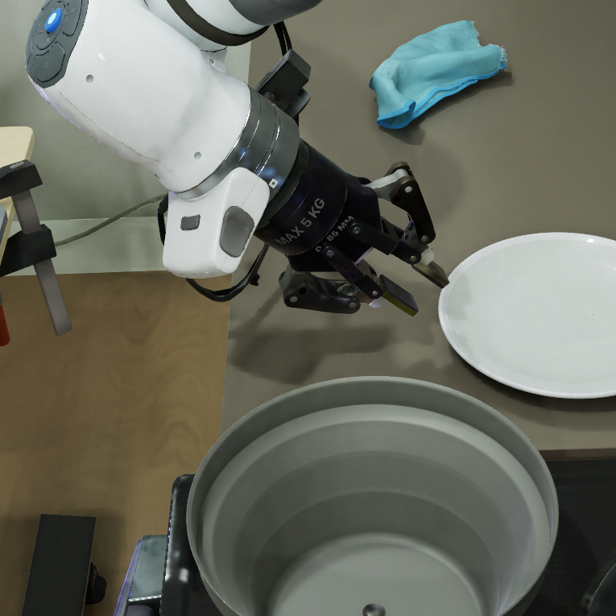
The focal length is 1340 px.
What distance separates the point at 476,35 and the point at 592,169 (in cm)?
25.1

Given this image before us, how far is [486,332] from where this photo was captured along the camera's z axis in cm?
107.3

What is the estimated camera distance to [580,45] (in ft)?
4.719

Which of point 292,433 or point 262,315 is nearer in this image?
point 292,433

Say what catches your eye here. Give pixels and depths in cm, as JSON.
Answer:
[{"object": "grey round container", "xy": [305, 478], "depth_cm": 87.9}, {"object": "blue towel", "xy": [442, 48], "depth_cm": 141.5}]

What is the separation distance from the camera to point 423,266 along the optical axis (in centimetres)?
99.7

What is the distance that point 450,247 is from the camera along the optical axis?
1.176 meters

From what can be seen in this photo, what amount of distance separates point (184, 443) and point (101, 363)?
27.1 cm

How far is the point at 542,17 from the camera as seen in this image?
1.491 m

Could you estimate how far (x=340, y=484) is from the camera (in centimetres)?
89.0

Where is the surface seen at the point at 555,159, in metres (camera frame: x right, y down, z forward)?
(0.234, -0.140, 1.273)

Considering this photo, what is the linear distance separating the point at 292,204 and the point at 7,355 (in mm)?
1686

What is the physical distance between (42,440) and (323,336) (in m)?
1.327

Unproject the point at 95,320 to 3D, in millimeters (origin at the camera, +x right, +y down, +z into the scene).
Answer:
(-405, 23, 2561)

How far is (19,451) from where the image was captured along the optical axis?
229.9 cm

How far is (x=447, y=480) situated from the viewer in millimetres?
871

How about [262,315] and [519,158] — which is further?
[519,158]

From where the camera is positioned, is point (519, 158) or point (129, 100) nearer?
point (129, 100)
